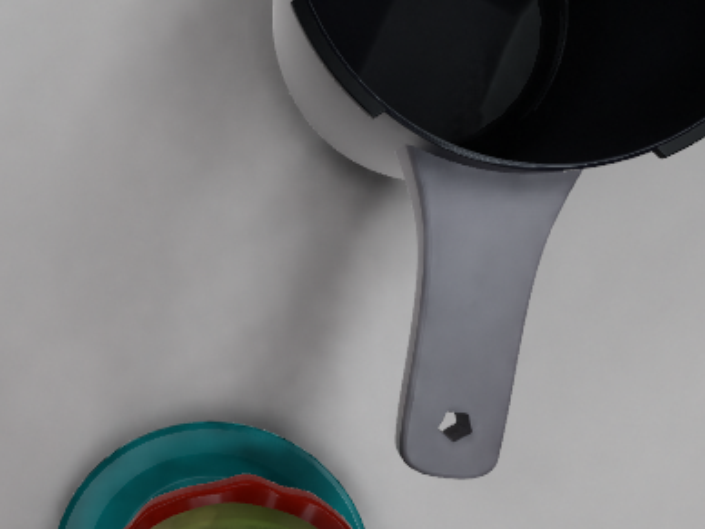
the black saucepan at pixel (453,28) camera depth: 220 mm.
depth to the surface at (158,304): 202 mm.
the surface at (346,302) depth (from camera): 216 mm.
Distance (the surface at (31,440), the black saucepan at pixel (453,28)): 200 mm.
